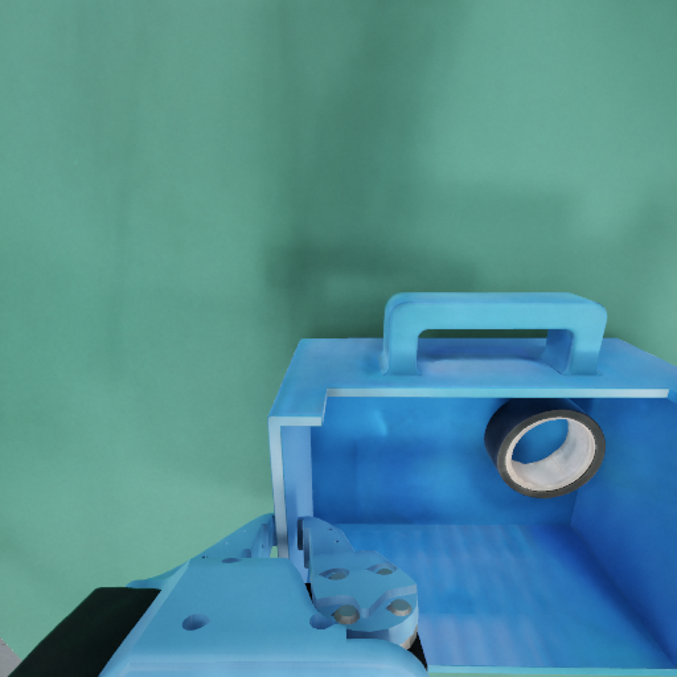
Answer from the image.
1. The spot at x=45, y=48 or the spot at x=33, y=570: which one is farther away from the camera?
The spot at x=33, y=570 is farther.
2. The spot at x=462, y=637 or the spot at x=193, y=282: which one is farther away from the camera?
The spot at x=193, y=282 is farther.
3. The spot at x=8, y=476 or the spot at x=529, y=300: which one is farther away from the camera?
The spot at x=8, y=476 is farther.
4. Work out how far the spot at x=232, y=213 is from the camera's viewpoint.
The depth is 18.7 cm.
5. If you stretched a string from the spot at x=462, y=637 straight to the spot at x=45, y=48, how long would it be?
Close to 32.3 cm.
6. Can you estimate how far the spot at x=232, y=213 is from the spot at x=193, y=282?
Estimated: 4.2 cm.
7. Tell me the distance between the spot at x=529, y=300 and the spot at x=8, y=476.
About 33.5 cm apart.
